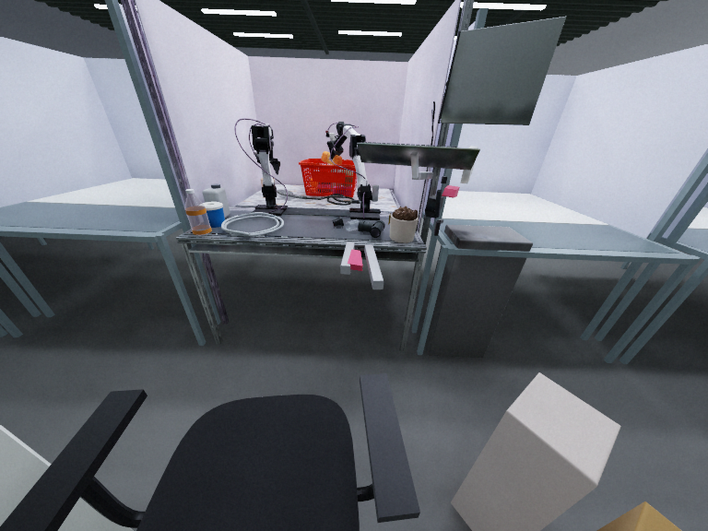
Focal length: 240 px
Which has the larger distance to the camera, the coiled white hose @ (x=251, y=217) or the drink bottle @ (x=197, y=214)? Between the coiled white hose @ (x=251, y=217) and the drink bottle @ (x=197, y=214), the object deeper in the scene is the coiled white hose.
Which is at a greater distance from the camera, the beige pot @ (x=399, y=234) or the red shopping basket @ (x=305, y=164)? Out of the beige pot @ (x=399, y=234) and the red shopping basket @ (x=305, y=164), the one further from the camera is the red shopping basket.
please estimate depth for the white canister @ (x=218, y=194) The white canister @ (x=218, y=194) lies at roughly 1.32 metres from the camera.
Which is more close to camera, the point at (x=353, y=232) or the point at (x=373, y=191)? Weighing the point at (x=353, y=232) against the point at (x=373, y=191) for camera distance, the nearer is the point at (x=353, y=232).
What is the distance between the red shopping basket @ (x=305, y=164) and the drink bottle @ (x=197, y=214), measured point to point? The vector from the red shopping basket @ (x=305, y=164) to the drink bottle @ (x=197, y=214) has a length of 0.89 metres.
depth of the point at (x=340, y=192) The distance from the camera to the point at (x=340, y=192) is 1.87 metres.
